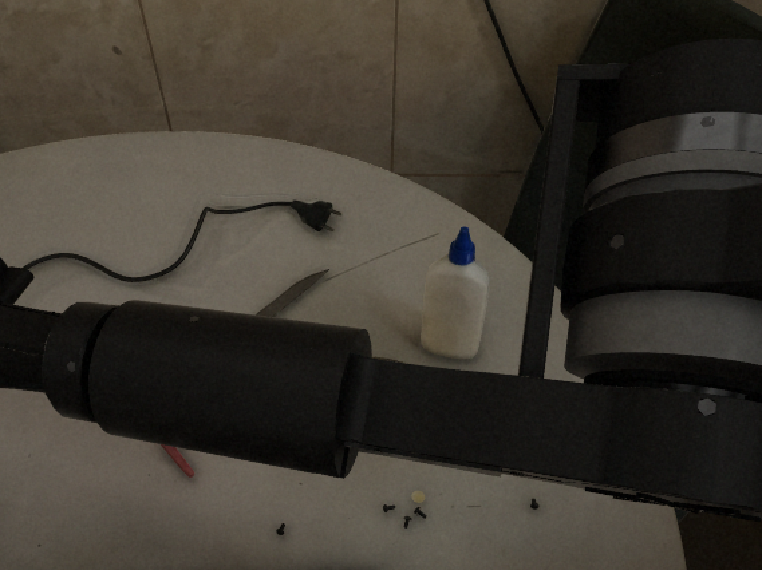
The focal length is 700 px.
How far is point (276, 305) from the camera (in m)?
0.69
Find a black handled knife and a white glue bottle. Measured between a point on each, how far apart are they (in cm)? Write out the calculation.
Black handled knife: at (269, 309), depth ≈ 69.0 cm
White glue bottle: at (465, 295), depth ≈ 57.2 cm
Difference across the image ≈ 16.7 cm
Depth difference = 69.0 - 57.2 = 11.8 cm
Distance = sqrt(difference across the image^2 + depth difference^2) = sqrt(16.7^2 + 11.8^2) = 20.4 cm
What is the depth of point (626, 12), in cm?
81.7
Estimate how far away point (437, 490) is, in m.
0.55
